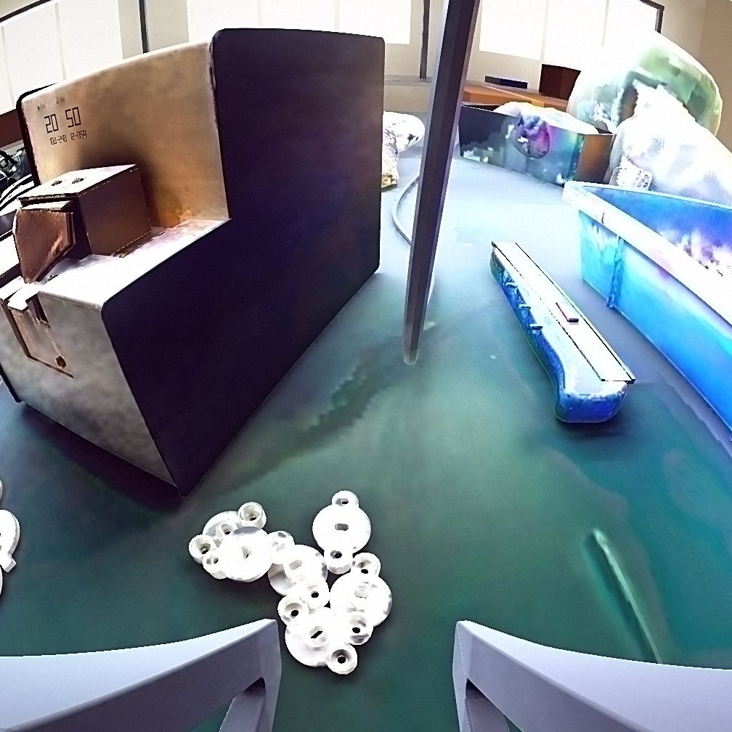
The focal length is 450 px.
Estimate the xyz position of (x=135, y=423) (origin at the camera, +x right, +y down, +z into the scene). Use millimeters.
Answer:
(-74, 17, 129)

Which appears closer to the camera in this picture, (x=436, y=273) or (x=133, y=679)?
(x=133, y=679)

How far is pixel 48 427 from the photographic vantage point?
175 mm

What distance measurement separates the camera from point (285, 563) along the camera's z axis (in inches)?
4.88

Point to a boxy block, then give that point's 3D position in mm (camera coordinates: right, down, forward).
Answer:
(153,354), at (-60, -4, 118)

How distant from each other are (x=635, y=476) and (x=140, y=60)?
0.237 meters

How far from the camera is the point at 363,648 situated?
109mm

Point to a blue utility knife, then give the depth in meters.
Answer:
[555, 327], 0.206 meters

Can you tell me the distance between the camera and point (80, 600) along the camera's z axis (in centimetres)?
11.4

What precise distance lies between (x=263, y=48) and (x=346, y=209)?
0.100m

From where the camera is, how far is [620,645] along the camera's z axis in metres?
0.103

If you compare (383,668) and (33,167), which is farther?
(33,167)

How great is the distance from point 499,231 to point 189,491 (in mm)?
304

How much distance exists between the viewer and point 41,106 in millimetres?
135

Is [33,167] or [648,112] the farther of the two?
[648,112]

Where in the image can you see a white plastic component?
(234, 559)

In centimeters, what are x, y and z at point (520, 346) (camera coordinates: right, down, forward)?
(7.9, -1.1, 22.1)

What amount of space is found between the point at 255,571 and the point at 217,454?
0.181ft

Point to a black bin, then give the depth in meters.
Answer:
(480, 132), 0.522 meters

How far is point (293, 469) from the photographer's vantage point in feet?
0.526

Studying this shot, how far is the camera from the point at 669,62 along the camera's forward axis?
1.281ft
